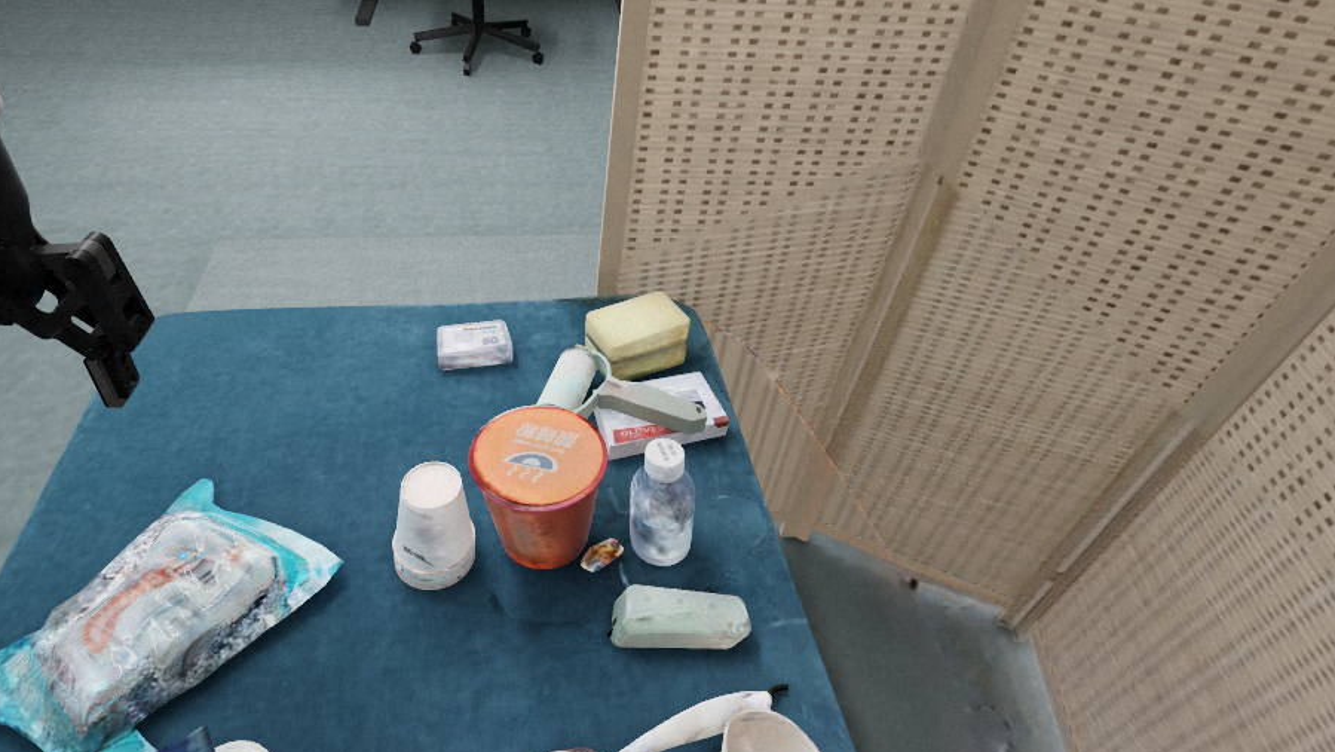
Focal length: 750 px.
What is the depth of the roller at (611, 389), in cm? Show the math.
True size ≈ 18.0 cm
Opposite edges: (551, 373), (706, 415)
Size in the image = √((706 − 551)² + (415 − 373)²) = 161 px
Distance from the camera = focal length × true size / size in the image = 750 × 18.0 / 161 = 83.9 cm
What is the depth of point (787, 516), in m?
1.60
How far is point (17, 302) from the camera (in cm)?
36.8
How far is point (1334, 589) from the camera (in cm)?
84.7
